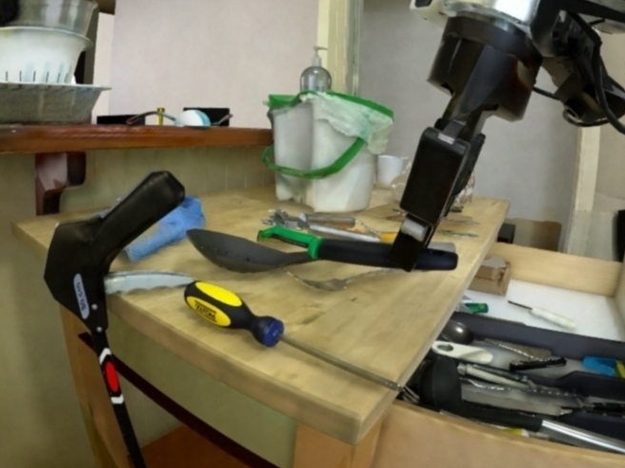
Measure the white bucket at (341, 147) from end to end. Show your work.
True size ≈ 23.4 cm
Opposite edges: (326, 212), (328, 90)
Size in the image = √((328 - 326)² + (212 - 90)²) = 122 px
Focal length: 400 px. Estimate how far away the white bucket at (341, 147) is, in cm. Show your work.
Distance from the camera = focal length · true size / size in the image = 400 · 23.4 / 122 = 76.7 cm
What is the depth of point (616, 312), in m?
0.655
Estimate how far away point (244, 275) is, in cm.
42.7
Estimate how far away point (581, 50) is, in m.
0.160
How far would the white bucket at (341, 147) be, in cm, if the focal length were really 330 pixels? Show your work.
Distance from the camera = focal length · true size / size in the image = 330 · 23.4 / 122 = 63.3 cm
